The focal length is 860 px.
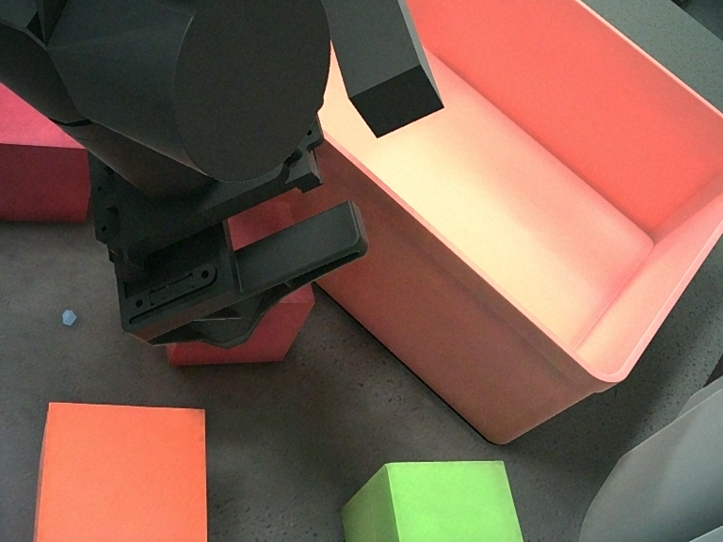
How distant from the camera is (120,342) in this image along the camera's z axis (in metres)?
0.43

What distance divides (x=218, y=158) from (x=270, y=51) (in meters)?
0.03

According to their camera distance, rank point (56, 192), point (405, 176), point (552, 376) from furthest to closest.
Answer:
point (405, 176)
point (56, 192)
point (552, 376)

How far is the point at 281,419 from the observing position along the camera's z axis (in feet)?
1.42

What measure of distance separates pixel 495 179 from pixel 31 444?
34.2 centimetres

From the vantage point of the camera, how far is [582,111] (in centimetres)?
59.3

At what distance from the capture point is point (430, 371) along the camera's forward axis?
0.46 metres

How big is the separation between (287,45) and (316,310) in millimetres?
266

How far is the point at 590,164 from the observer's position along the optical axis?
60.8 cm

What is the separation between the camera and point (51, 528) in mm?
311

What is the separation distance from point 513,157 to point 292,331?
0.25 metres

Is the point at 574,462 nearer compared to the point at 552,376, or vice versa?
the point at 552,376

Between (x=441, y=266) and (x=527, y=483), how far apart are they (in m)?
0.14

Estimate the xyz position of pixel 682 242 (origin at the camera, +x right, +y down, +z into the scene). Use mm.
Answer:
(195, -17, 525)

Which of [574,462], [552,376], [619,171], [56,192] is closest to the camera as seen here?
[552,376]

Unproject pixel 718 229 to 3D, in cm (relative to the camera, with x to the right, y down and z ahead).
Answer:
(19.7, -2.3, 47.5)

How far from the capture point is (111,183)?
13.81 inches

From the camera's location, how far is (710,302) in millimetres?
600

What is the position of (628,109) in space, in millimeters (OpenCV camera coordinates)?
(177, -107, 574)

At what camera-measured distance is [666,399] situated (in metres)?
0.53

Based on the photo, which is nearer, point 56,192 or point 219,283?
point 219,283

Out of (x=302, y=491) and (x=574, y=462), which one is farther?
(x=574, y=462)

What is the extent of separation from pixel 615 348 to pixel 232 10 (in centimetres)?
29.5
